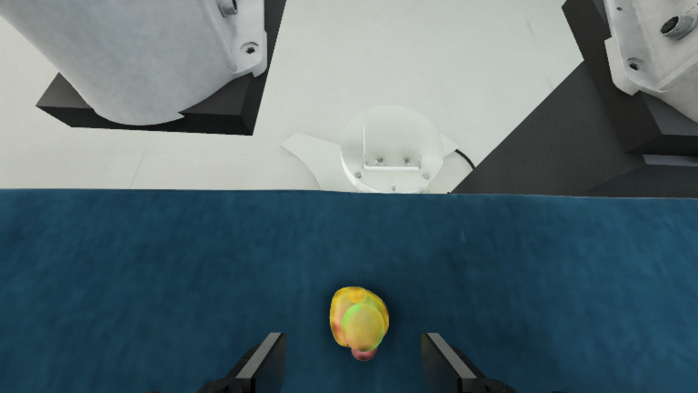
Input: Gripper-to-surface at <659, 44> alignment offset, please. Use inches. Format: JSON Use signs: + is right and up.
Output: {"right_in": 10.4, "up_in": 8.5}
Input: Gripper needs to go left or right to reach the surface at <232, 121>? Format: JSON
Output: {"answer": "left"}
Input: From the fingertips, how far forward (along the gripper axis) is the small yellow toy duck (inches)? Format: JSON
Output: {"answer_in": 0.4}
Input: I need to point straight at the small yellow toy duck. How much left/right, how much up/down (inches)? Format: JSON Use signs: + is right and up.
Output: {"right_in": 0.1, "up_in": 0.3}
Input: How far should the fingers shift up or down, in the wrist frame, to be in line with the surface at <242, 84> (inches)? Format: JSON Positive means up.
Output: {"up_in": 7.1}
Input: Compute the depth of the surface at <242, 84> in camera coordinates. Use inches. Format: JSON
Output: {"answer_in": 8.0}
